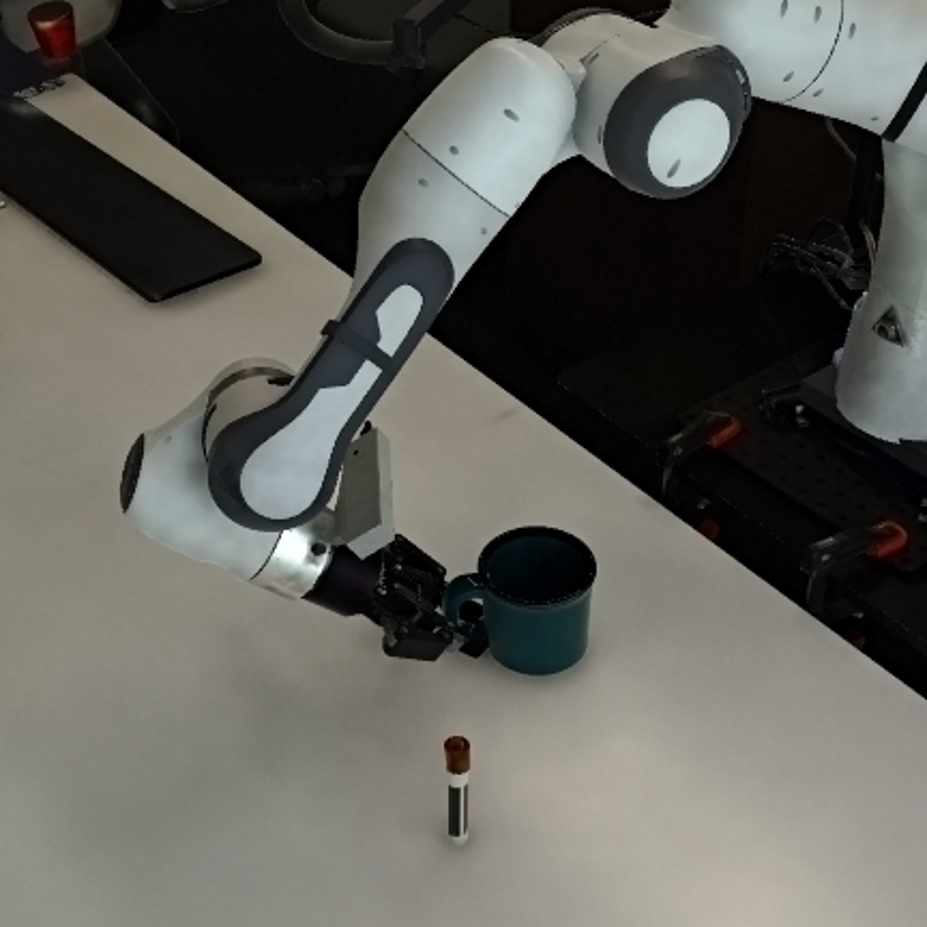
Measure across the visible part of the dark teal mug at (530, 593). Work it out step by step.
Real size ≈ 12.6 cm
Edges: (481, 551), (587, 641)
Size in the image = √((587 - 481)² + (641 - 551)²) = 139 px
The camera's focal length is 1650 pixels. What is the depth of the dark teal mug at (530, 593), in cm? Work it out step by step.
Distance = focal length · real size / size in the image = 1650 · 12.6 / 139 = 149.6 cm
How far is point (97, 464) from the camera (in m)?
1.75
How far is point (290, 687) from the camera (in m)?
1.49
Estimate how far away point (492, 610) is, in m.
1.45
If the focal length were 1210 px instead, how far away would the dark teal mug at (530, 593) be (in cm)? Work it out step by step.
Distance = focal length · real size / size in the image = 1210 · 12.6 / 139 = 109.7 cm
